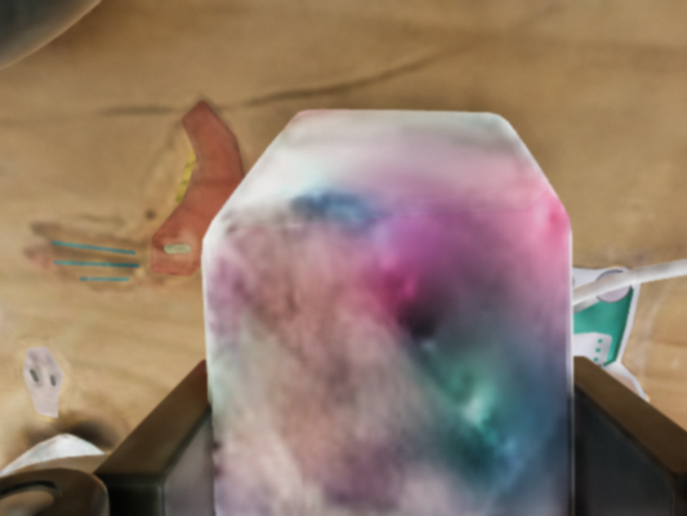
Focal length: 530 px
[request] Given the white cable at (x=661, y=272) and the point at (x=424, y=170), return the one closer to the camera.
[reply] The point at (x=424, y=170).
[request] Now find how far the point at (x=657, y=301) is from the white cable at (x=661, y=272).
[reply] 21 millimeters.
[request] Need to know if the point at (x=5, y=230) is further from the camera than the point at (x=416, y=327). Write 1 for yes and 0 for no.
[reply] 1
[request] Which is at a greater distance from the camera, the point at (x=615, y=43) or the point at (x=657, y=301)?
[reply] The point at (x=657, y=301).
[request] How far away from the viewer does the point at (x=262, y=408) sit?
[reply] 64 millimeters.
